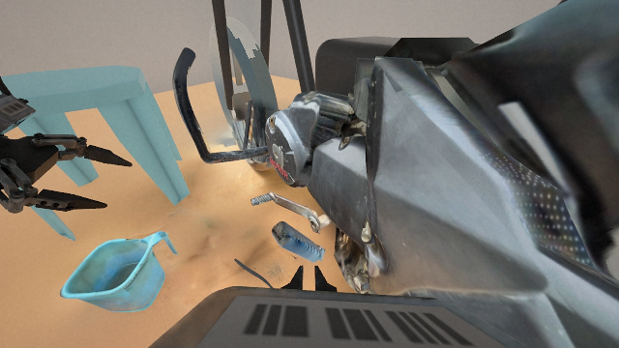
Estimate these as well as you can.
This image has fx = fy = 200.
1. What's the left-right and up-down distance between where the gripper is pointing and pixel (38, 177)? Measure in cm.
Jog 35.5 cm left and 5.0 cm up.
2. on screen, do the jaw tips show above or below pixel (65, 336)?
The jaw tips appear above pixel (65, 336) in the picture.
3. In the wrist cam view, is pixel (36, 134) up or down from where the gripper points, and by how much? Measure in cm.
Shift 10.6 cm up to line up.
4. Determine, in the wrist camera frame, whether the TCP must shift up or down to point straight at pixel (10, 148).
Up.
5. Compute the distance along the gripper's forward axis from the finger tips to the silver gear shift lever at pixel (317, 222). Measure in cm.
Still 16.5 cm.
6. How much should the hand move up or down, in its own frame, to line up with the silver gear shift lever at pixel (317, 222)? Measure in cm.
The gripper should go 3.2 cm down.
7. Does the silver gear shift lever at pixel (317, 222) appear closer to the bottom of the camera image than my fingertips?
No.
